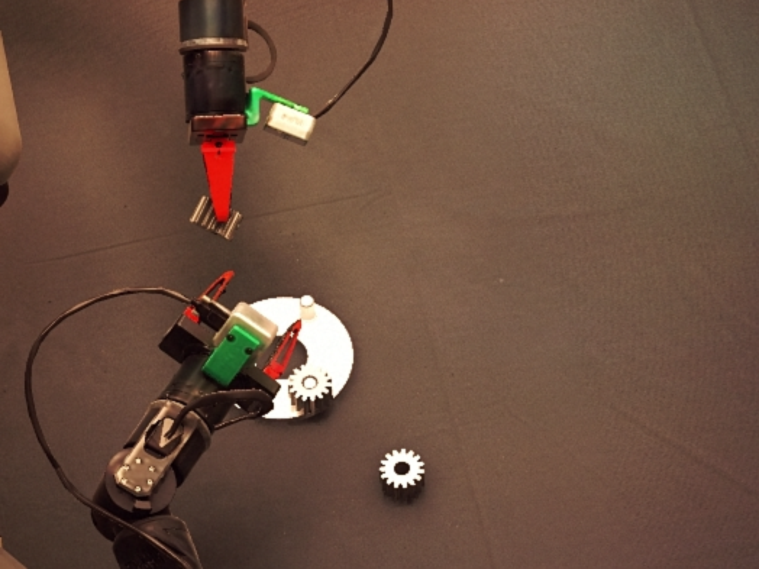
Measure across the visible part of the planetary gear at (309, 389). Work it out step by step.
Real size ≈ 4.4 cm
Edge pixels: (307, 368), (313, 413)
Size in the image = √((313 - 307)² + (413 - 368)²) = 45 px
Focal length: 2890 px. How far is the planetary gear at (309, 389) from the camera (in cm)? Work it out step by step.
Depth = focal length × real size / size in the image = 2890 × 4.4 / 45 = 282.6 cm
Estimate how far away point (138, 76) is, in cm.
298.4
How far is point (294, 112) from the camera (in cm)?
263.7
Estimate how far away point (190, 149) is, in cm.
293.2
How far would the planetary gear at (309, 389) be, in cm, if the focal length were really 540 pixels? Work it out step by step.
Depth = focal length × real size / size in the image = 540 × 4.4 / 45 = 52.8 cm
